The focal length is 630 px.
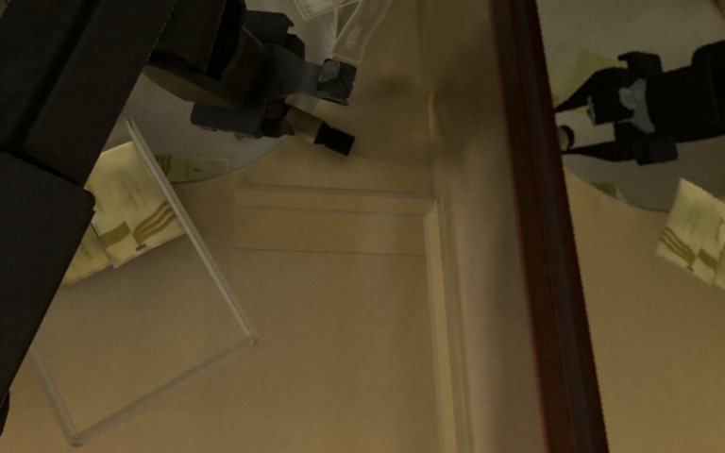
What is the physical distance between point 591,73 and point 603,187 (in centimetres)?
6.4

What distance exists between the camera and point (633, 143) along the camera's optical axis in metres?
0.29

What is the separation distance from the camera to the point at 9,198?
0.30 metres

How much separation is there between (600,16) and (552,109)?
0.06m

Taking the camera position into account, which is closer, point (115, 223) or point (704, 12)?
point (704, 12)

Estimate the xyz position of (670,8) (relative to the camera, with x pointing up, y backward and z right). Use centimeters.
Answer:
(9.4, -27.3, 13.3)

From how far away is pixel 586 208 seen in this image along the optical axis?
1.092 ft

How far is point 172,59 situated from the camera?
0.42 meters

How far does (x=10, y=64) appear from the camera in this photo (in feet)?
1.11

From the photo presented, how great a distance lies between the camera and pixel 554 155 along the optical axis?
0.37 m

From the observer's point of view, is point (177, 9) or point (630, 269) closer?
point (630, 269)

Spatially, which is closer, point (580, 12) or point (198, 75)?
point (580, 12)

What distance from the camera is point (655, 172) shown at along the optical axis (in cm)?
27.8

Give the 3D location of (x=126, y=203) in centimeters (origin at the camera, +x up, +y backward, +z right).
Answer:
(2.0, -54.3, -20.2)

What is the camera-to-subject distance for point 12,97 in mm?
326

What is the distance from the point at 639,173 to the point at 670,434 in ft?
0.37

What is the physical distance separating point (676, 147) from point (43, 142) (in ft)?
0.99
